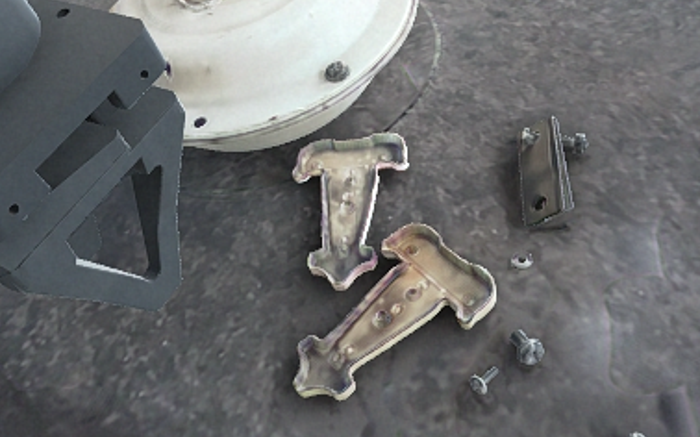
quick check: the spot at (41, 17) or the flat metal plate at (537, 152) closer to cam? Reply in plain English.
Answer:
The spot at (41, 17), it seems.
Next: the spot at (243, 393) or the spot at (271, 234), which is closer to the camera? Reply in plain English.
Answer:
The spot at (243, 393) is the nearer one.
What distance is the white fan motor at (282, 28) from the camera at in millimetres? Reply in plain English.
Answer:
Roughly 355 mm from the viewpoint.
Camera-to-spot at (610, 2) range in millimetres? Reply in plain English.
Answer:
Maybe 426 mm.
